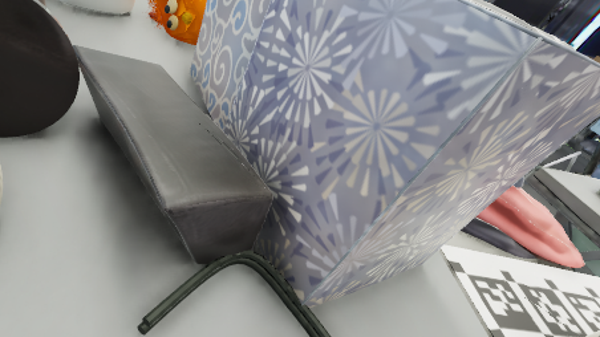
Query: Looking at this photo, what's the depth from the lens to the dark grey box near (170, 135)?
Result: The scene depth at the dark grey box near (170, 135) is 0.133 m.
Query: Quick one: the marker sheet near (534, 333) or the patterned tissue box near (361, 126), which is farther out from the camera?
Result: Looking at the patterned tissue box near (361, 126) and the marker sheet near (534, 333), the one further back is the marker sheet.
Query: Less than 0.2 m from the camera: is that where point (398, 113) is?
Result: yes
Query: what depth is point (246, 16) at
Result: The z-distance from the camera to point (246, 16) is 0.212 m.
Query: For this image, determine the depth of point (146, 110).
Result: Measured from the camera, point (146, 110) is 0.143 m away.
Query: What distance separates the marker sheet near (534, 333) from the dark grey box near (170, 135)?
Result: The straight-line distance between the marker sheet near (534, 333) and the dark grey box near (170, 135) is 0.255 m.
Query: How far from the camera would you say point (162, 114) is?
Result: The camera sees point (162, 114) at a depth of 0.146 m.
